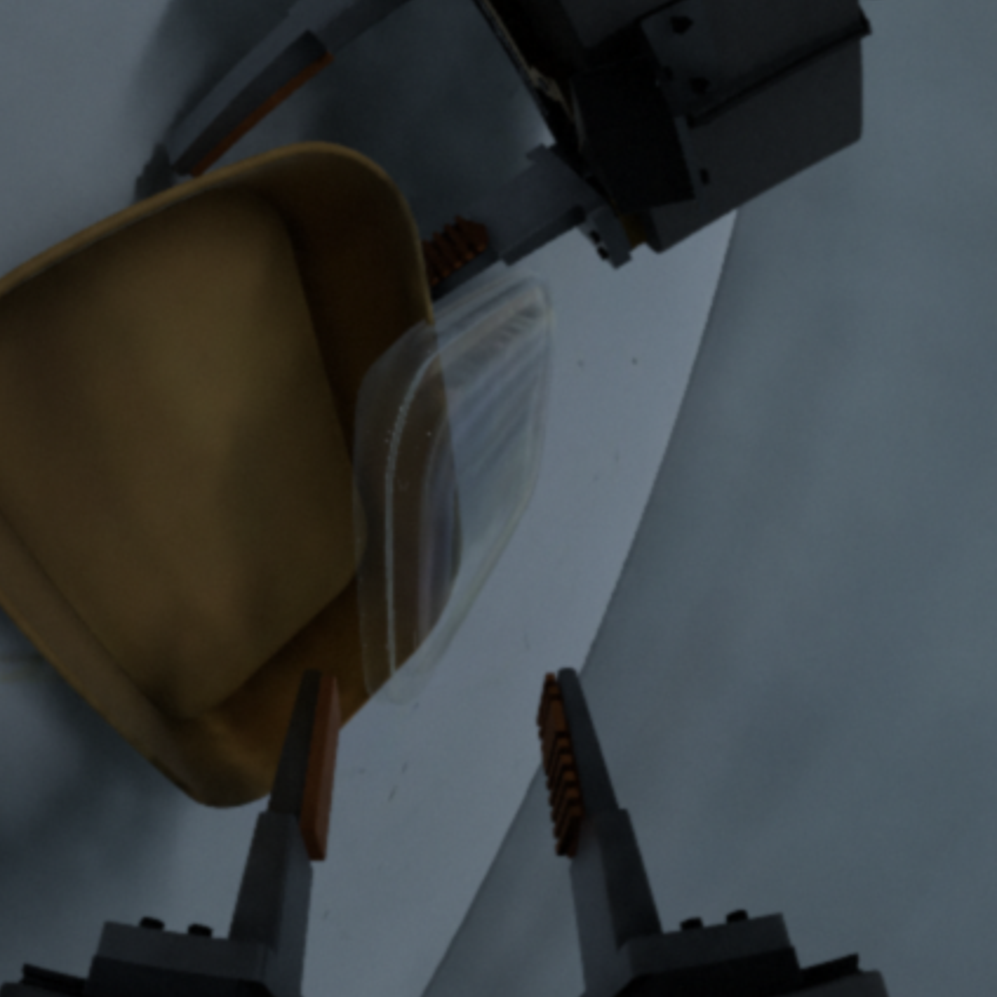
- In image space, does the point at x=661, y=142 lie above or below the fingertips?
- The point at x=661, y=142 appears above the fingertips in the image.
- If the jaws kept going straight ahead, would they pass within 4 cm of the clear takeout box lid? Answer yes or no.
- yes
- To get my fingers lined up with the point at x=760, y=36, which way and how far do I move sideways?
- 7.4 cm to the right or so.
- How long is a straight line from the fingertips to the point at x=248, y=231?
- My estimate: 12.3 cm.
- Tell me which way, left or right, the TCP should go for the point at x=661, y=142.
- Going by the photo, right.
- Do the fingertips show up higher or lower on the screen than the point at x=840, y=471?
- In the camera image, the fingertips appear lower than the point at x=840, y=471.
